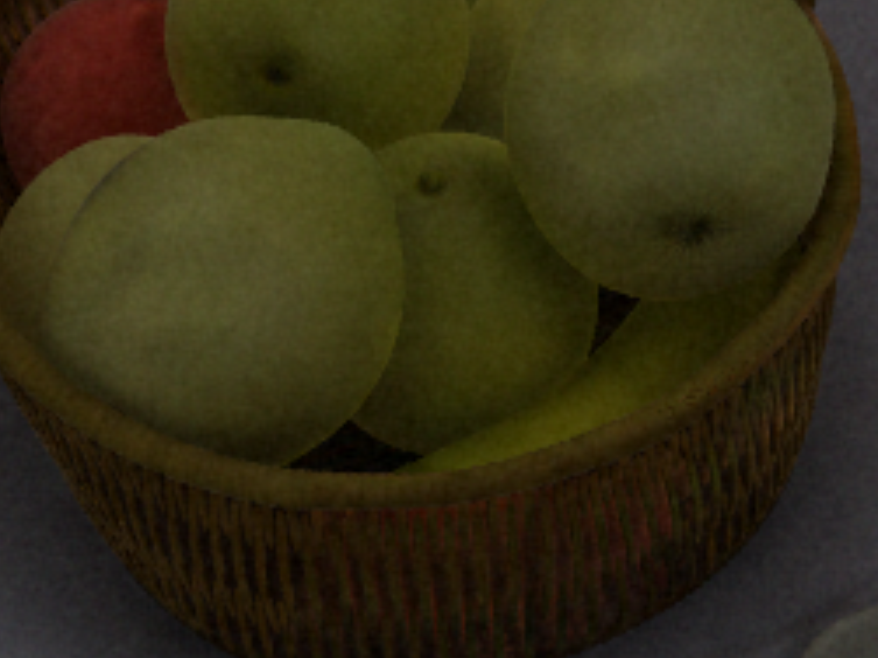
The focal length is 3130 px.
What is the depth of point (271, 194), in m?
0.66
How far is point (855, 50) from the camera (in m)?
0.86
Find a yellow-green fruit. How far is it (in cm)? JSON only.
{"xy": [662, 162], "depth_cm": 66.6}
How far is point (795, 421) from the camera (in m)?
0.72
